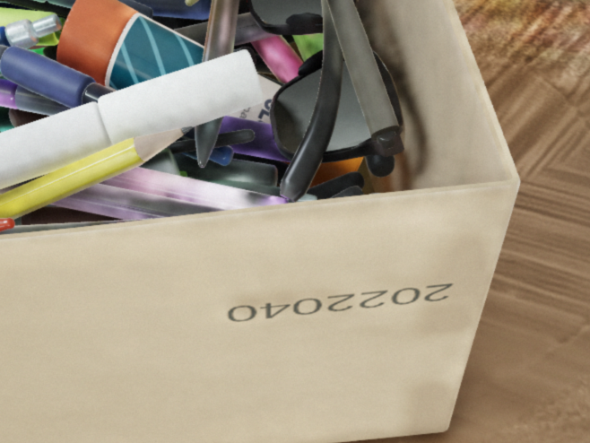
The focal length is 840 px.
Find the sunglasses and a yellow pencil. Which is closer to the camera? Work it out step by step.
Sunglasses: at (344, 117), depth ≈ 25.3 cm
Yellow pencil: at (57, 186), depth ≈ 22.8 cm
Comparison: 22.8 < 25.3
Closer: yellow pencil
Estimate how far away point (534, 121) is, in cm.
34.2
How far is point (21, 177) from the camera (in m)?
0.23
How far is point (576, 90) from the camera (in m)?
0.35
